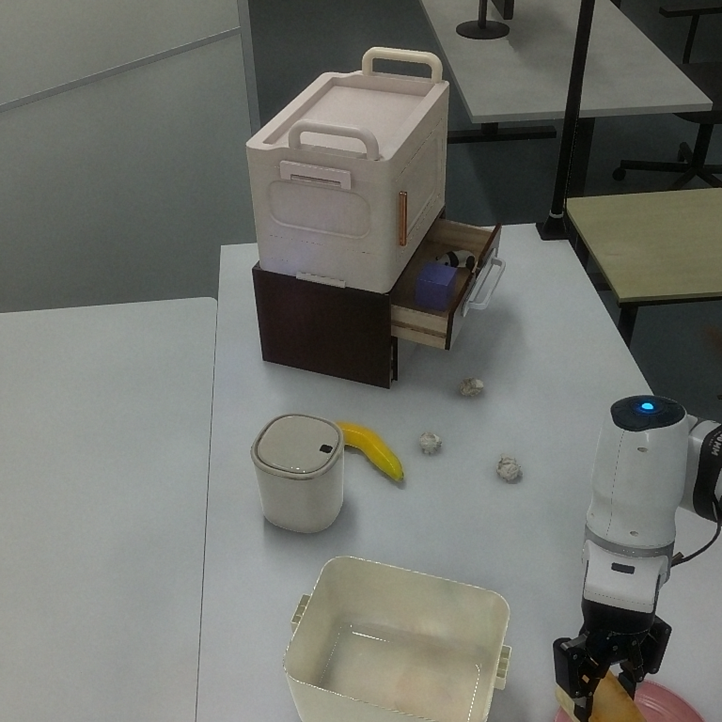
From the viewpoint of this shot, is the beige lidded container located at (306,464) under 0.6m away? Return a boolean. false
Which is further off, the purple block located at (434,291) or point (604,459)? the purple block located at (434,291)
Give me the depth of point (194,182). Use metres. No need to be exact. 2.4m
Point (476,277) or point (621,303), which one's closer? point (476,277)
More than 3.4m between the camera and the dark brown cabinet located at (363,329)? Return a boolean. false
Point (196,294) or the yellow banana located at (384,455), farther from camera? point (196,294)
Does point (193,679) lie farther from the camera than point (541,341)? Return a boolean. false
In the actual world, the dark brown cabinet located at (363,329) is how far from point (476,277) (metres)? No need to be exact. 0.2m
